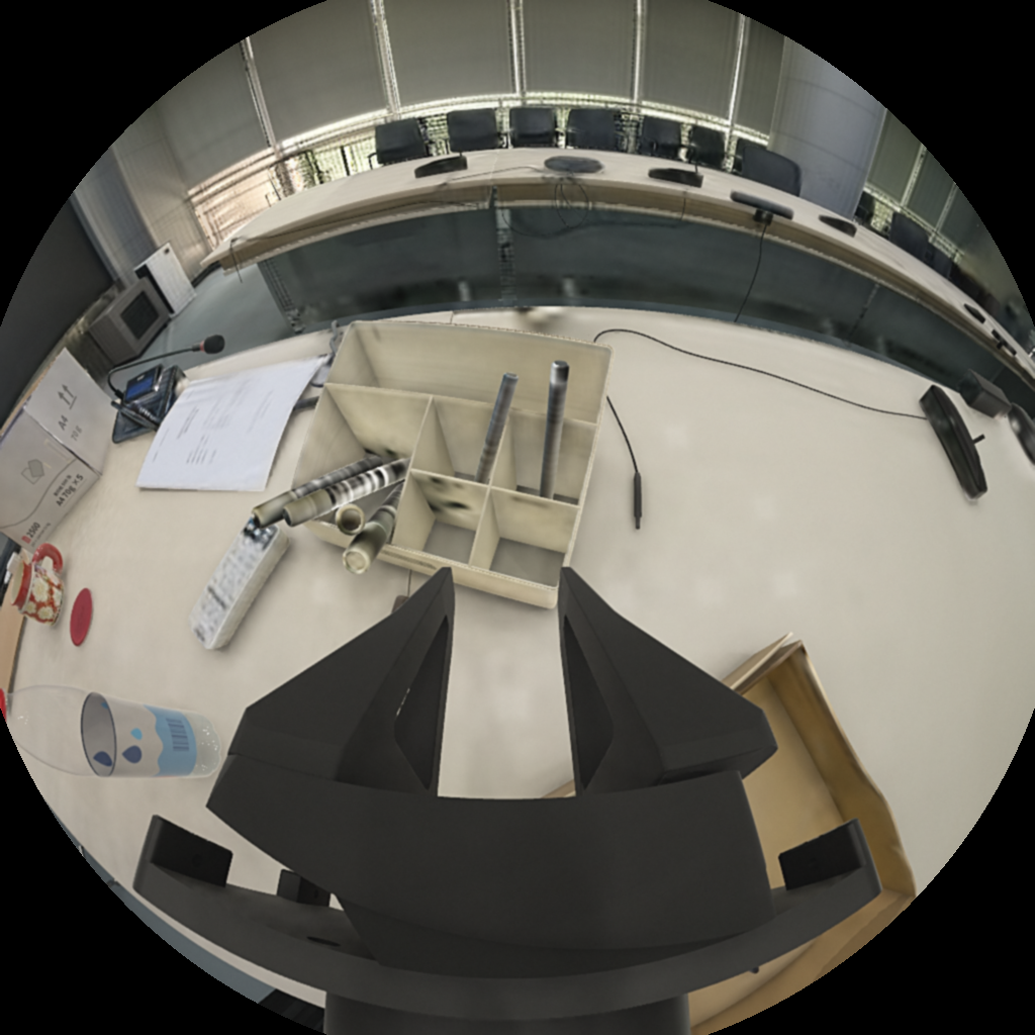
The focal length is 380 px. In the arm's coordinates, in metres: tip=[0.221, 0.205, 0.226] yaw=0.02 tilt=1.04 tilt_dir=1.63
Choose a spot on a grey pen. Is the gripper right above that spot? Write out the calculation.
Grey pen: pixel (555, 385)
Where the gripper would land: (522, 651)
Gap right in the picture ~ 0.026 m
Gap up in the picture ~ 0.131 m
Picture right, in the arm's axes = (cos(yaw), sin(yaw)) = (cos(0.02), sin(0.02)) = (1.000, 0.020)
Picture up, in the arm's axes = (-sin(yaw), cos(yaw)) = (-0.020, 1.000)
Move = gap right * picture right + gap up * picture up = 0.026 * (1.000, 0.020) + 0.131 * (-0.020, 1.000) = (0.023, 0.132) m
Target = tip + move = (0.221, 0.205) + (0.023, 0.132) = (0.244, 0.337) m
Length of the move = sqrt(0.023**2 + 0.132**2) = 0.134 m
Lined up (within 0.02 m)? 0.134 >= 0.02, so no
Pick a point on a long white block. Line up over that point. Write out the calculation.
Long white block: pixel (252, 572)
Where the gripper would land: (522, 651)
Gap right in the picture ~ -0.236 m
Gap up in the picture ~ 0.050 m
Picture right, in the arm's axes = (cos(yaw), sin(yaw)) = (cos(0.02), sin(0.02)) = (1.000, 0.020)
Picture up, in the arm's axes = (-sin(yaw), cos(yaw)) = (-0.020, 1.000)
Move = gap right * picture right + gap up * picture up = -0.236 * (1.000, 0.020) + 0.050 * (-0.020, 1.000) = (-0.237, 0.045) m
Target = tip + move = (0.221, 0.205) + (-0.237, 0.045) = (-0.016, 0.250) m
Length of the move = sqrt((-0.237)**2 + 0.045**2) = 0.241 m
Lined up to begin with (within 0.02 m)? 0.241 >= 0.02, so no
